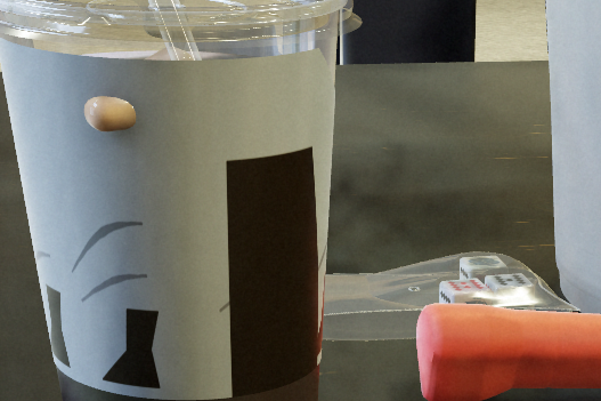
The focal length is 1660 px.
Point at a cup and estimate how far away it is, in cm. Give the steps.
Pixel: (136, 206)
Edges: (45, 318), (322, 321)
Apparent span = sqrt((322 - 45)^2 + (321 - 318)^2) = 277 px
Real span ≈ 7.0 cm
Depth = focal length * real span / apparent span = 1660 * 7.0 / 277 = 41.9 cm
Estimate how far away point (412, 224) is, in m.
0.770
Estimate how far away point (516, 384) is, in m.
0.567
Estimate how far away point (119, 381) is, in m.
0.410
